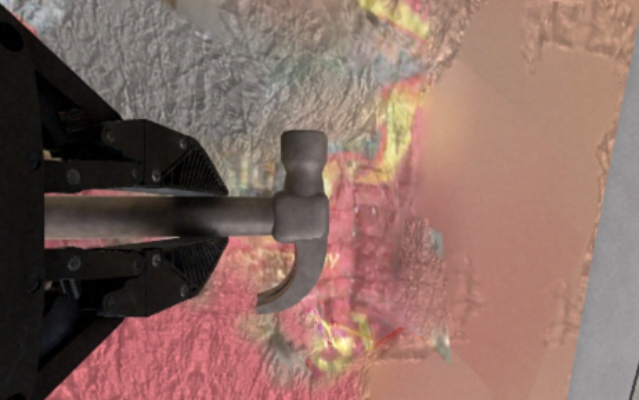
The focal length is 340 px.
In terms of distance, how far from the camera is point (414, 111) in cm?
26.0

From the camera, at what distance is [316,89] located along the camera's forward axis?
24.9 centimetres

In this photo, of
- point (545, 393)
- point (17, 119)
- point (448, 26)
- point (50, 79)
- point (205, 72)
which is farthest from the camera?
point (545, 393)

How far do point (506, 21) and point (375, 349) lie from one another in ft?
0.916

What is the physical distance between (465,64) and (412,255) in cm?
15.5

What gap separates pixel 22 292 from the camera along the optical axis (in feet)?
0.222

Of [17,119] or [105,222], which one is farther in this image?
[105,222]

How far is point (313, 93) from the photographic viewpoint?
249 millimetres

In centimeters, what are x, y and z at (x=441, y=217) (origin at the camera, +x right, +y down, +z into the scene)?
(9.9, 1.5, 26.8)

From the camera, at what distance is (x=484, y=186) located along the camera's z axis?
272mm

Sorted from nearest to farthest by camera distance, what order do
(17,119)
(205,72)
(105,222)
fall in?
(17,119) < (105,222) < (205,72)

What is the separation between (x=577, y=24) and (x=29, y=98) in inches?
14.32

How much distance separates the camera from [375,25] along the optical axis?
0.252 m

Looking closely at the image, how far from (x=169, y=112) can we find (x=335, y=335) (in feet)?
0.649

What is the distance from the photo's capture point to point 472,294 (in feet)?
0.899

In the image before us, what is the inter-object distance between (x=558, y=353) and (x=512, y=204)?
144 millimetres

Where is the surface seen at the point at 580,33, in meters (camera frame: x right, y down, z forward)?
(0.219, -0.139, 0.278)

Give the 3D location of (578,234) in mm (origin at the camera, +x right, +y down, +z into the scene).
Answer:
(231, 31, 287)

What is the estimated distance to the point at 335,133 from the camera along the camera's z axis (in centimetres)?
25.2

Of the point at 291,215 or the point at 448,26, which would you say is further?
the point at 448,26

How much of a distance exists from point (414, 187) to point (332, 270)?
90 mm

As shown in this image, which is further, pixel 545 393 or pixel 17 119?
pixel 545 393

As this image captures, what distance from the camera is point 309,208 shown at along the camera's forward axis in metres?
0.187
